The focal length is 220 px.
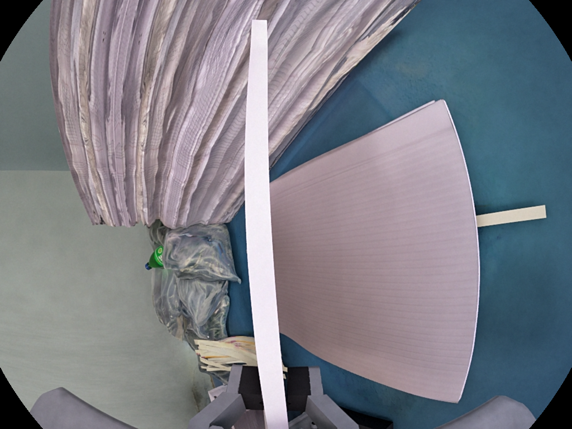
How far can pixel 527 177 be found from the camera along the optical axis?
0.115m

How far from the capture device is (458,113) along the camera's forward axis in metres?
0.172

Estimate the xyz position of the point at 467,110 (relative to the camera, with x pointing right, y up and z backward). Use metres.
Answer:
(0.191, 0.109, -0.162)

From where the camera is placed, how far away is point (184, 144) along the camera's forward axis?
0.347 metres

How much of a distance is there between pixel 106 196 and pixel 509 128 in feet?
2.242

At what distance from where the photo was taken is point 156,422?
70.9 cm

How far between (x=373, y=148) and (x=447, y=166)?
9.2 centimetres

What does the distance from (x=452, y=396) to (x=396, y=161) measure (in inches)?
10.06

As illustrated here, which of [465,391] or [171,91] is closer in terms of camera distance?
[465,391]

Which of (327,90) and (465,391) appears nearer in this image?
(465,391)

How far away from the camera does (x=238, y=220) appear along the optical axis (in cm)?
63.9

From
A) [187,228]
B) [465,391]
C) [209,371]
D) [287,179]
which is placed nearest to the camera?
[465,391]

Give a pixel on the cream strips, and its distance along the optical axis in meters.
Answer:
(209, 343), 0.703 meters

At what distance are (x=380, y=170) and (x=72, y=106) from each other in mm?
441

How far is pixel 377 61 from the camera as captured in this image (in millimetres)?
253

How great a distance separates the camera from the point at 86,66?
0.159m

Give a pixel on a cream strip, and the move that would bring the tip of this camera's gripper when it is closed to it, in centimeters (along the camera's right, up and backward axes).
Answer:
(524, 216), offset (19.9, 7.3, -1.8)

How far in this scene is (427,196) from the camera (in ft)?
0.598

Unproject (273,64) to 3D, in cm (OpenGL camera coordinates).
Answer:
(-1.7, 20.8, -26.2)
